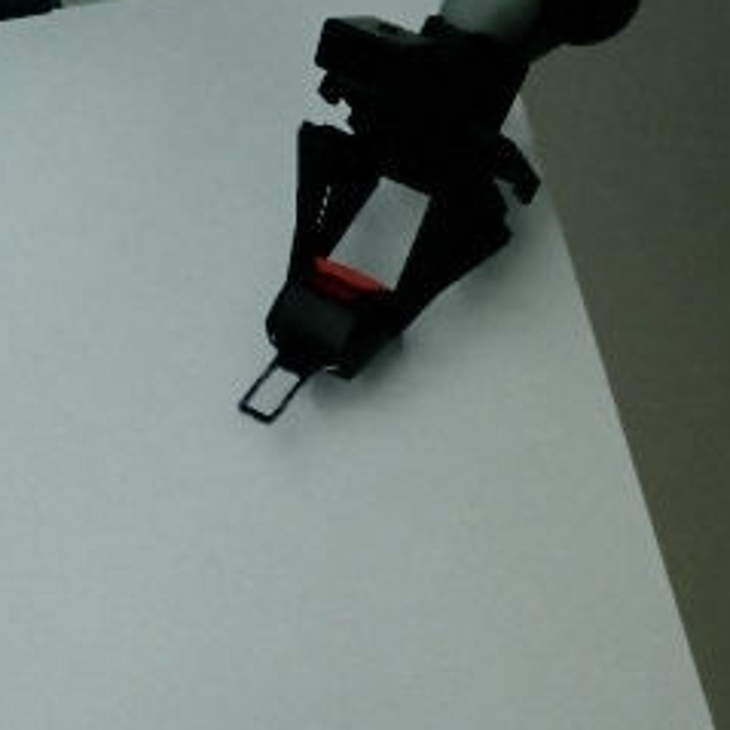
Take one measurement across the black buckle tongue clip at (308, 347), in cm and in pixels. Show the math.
Physical size ~ 4.8 cm
Edge pixels: (266, 326), (359, 373)
Apparent size = sqrt((359 - 266)**2 + (373 - 326)**2) = 104 px
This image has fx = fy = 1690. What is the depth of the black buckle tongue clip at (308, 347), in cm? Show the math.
Distance from the camera = focal length * physical size / apparent size = 1690 * 4.8 / 104 = 78.0 cm
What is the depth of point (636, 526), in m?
0.75
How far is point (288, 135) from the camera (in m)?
0.91
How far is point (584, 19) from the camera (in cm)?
80.9
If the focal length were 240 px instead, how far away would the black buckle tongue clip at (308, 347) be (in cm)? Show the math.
Distance from the camera = focal length * physical size / apparent size = 240 * 4.8 / 104 = 11.1 cm
